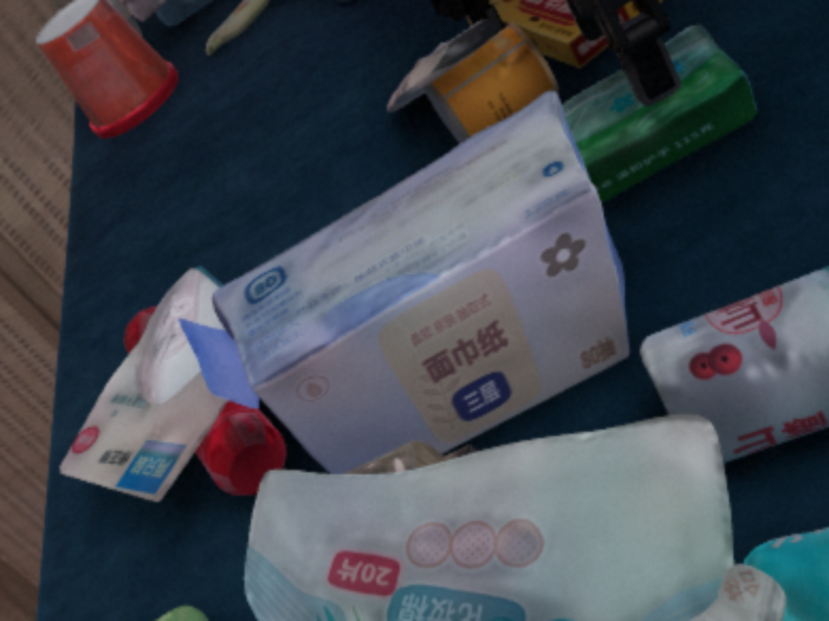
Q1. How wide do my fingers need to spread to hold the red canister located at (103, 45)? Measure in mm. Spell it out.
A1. ninety-three millimetres

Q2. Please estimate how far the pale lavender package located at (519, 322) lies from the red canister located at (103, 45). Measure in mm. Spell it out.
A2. seven hundred eleven millimetres

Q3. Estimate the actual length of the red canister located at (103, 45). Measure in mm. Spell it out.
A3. one hundred thirty-eight millimetres

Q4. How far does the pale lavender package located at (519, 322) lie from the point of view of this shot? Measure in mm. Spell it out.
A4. four hundred ninety-four millimetres

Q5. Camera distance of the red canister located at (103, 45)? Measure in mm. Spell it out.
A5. one thousand ninety millimetres

